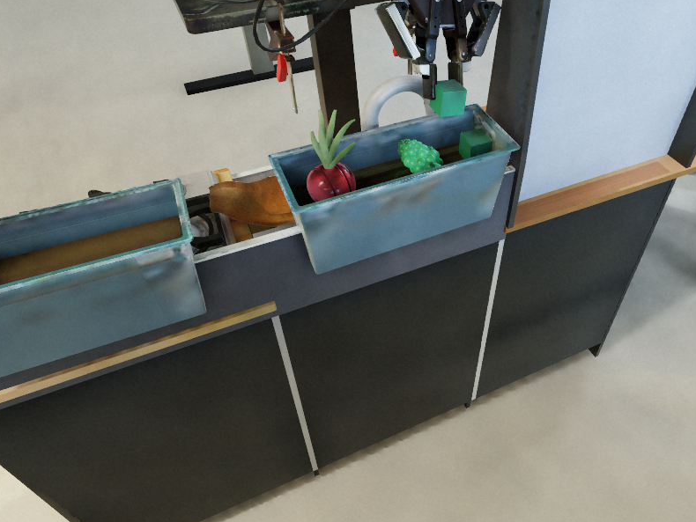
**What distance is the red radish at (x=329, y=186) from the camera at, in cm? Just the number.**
55.9

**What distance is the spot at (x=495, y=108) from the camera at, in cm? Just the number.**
65.5

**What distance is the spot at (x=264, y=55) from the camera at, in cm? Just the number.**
214.4

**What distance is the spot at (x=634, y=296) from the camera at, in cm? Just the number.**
132.0

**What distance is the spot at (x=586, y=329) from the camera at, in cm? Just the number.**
109.3

